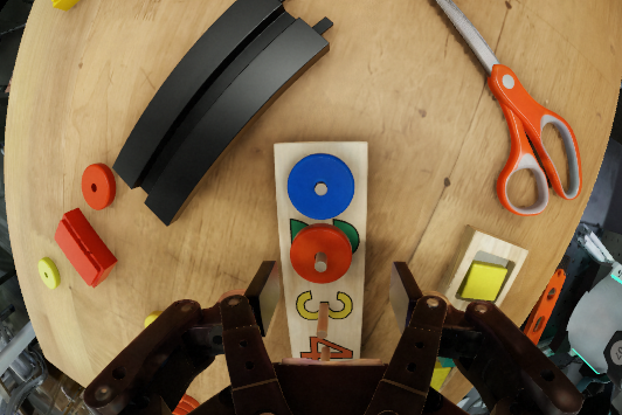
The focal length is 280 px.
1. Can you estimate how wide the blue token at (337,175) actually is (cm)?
3.6cm
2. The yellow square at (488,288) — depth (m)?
0.183m
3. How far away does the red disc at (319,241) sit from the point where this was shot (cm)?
15.9cm
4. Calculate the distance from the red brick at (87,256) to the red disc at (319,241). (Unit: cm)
19.2cm
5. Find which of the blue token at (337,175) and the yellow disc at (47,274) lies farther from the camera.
The yellow disc
